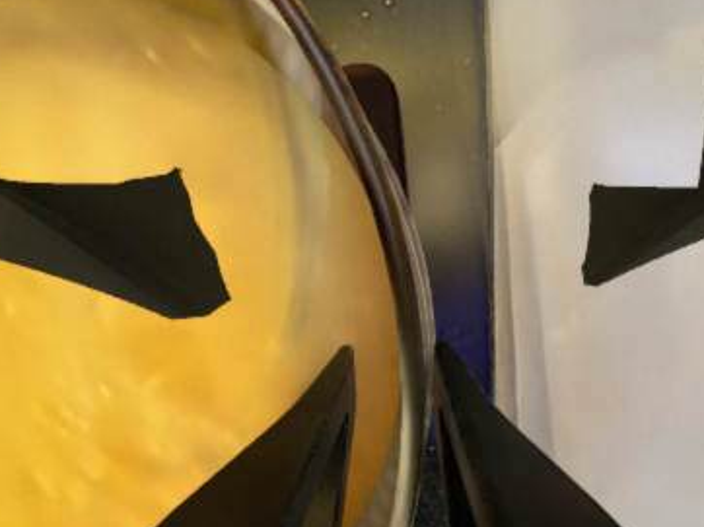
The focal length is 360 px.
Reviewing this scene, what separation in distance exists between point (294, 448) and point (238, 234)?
0.320 ft

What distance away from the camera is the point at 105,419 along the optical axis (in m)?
0.16

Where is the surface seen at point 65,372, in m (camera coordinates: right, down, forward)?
(-0.118, 0.048, 0.168)

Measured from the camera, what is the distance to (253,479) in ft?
0.18

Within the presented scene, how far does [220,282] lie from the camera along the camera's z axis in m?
0.02

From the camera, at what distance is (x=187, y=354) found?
0.15m

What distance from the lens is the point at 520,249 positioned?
286 millimetres

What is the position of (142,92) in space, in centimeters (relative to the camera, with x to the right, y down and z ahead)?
(-7.5, -6.2, 15.2)

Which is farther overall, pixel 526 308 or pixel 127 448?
pixel 526 308

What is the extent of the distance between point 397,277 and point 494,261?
24.9 centimetres

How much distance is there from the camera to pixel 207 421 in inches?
5.92

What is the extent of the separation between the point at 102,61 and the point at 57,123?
0.101ft

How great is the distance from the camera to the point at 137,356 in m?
0.16

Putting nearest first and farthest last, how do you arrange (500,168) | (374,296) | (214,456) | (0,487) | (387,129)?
(374,296), (214,456), (0,487), (387,129), (500,168)

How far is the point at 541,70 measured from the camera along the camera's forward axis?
0.28 meters

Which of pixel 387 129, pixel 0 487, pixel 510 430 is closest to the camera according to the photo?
pixel 510 430

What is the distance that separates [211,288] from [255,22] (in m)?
0.14

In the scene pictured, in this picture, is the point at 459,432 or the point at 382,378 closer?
the point at 459,432

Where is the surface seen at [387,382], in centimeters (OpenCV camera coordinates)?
(1.5, 4.5, 12.9)

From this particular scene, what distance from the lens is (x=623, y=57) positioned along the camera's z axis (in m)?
0.26

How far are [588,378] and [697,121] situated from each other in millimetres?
214

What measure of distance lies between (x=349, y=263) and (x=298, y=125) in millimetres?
52

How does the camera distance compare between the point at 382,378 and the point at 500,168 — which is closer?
the point at 382,378
